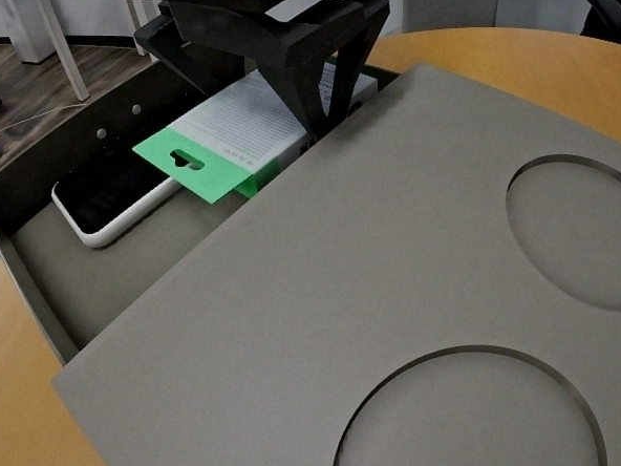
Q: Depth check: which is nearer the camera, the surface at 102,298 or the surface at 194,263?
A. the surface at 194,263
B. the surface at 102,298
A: A
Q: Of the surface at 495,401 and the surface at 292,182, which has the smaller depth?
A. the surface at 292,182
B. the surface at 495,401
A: B
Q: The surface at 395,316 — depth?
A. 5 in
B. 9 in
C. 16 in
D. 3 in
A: A
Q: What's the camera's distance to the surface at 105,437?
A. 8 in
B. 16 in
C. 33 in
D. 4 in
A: D
